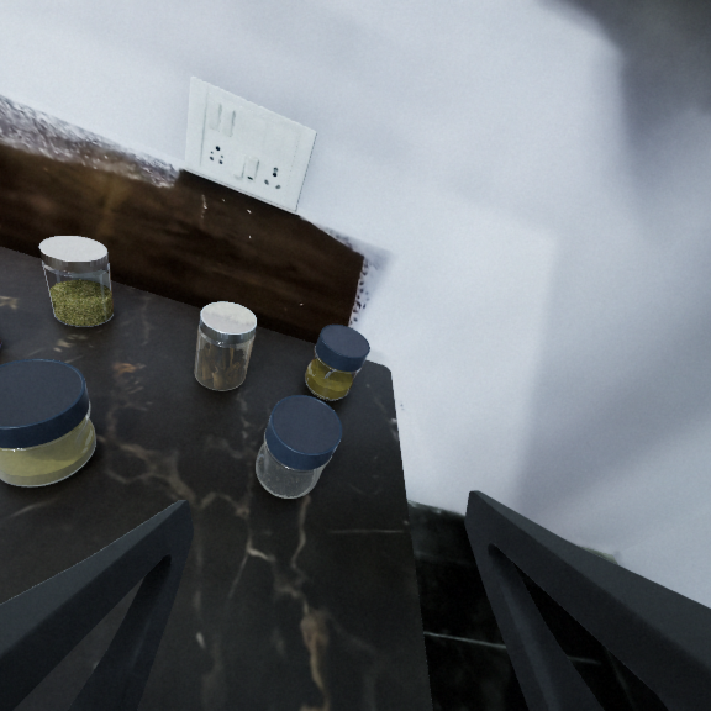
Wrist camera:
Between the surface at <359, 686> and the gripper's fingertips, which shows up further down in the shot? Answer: The surface at <359, 686>
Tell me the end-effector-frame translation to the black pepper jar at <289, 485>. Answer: Left: 4.5 centimeters, down: 18.5 centimeters, forward: 23.3 centimeters
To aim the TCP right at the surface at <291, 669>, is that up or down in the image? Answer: Down
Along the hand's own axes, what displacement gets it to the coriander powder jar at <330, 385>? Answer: Right: 0.5 centimeters, down: 13.5 centimeters, forward: 41.1 centimeters
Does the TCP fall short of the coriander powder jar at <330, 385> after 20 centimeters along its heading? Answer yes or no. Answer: Yes
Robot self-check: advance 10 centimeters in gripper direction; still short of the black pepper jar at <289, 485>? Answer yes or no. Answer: Yes
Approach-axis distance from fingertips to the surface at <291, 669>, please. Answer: 10.9 centimeters
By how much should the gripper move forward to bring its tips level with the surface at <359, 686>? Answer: 10.6 centimeters
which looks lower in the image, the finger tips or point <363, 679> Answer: Point <363, 679>
